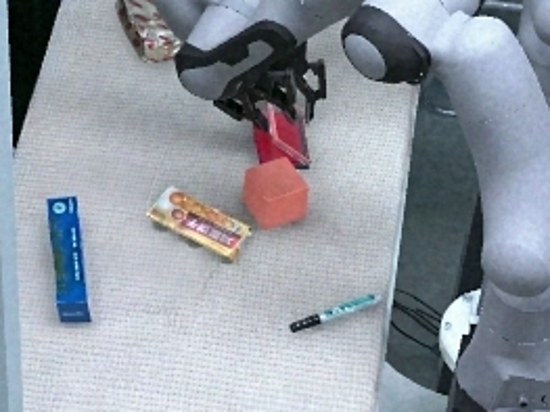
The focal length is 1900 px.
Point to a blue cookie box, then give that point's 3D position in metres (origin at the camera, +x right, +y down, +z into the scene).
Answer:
[67,231], at (-0.305, 0.037, 2.794)

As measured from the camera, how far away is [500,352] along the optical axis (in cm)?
260.7

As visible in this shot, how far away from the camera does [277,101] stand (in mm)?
2887

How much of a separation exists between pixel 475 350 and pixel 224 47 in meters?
0.550

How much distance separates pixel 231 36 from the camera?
2.572 metres

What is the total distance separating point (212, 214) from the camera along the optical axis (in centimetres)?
288.2

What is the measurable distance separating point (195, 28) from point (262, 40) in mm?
185

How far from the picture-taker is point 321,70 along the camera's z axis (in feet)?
9.838

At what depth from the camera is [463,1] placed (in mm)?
2365

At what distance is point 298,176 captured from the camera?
287.7 centimetres

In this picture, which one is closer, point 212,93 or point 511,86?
point 511,86

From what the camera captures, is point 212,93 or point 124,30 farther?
point 124,30

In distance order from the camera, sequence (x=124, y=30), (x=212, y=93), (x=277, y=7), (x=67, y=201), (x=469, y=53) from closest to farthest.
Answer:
1. (x=469, y=53)
2. (x=277, y=7)
3. (x=212, y=93)
4. (x=67, y=201)
5. (x=124, y=30)

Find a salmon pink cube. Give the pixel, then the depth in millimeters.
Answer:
[264,195], 2845 millimeters

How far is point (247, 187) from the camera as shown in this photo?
2.895 meters

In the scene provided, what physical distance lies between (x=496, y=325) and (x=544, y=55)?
1.641ft

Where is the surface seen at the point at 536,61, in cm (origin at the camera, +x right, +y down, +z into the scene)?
(39.6, -21.8, 288.6)

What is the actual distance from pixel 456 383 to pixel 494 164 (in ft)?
1.476

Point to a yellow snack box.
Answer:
(233,235)

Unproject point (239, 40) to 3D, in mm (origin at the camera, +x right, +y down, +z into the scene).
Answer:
(-48, -221, 2545)
